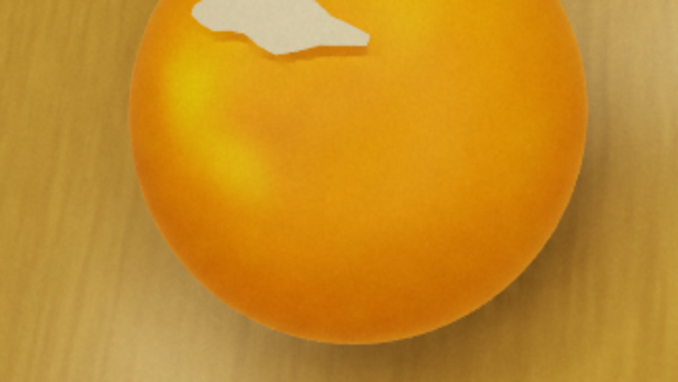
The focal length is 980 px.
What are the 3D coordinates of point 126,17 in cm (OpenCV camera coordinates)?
(-4.4, -3.7, 21.7)

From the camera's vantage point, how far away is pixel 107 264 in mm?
206

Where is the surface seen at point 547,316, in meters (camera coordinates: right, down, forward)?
(0.038, 0.023, 0.178)

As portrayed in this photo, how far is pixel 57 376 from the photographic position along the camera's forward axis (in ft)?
0.668

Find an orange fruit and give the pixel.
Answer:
[359,168]

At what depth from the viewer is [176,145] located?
0.142 metres

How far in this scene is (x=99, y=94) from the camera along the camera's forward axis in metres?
0.215

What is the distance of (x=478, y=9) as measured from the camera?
0.135m

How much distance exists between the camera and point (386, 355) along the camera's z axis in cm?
18.5

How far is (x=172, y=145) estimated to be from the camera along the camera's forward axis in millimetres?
143

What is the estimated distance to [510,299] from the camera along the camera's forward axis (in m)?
0.181
